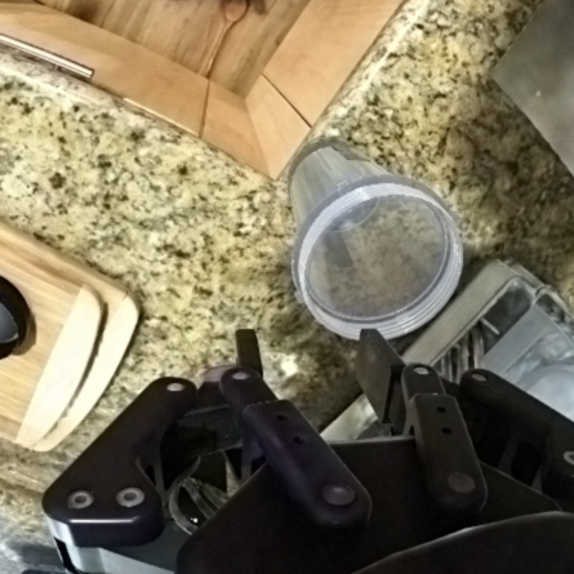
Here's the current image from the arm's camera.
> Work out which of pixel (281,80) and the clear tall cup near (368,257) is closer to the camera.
The clear tall cup near (368,257).
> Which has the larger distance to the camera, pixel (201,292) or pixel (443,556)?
Pixel (201,292).
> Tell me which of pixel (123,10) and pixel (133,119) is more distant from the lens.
Pixel (123,10).
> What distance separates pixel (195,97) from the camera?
27.1 inches.
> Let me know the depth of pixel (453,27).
12.3 inches.
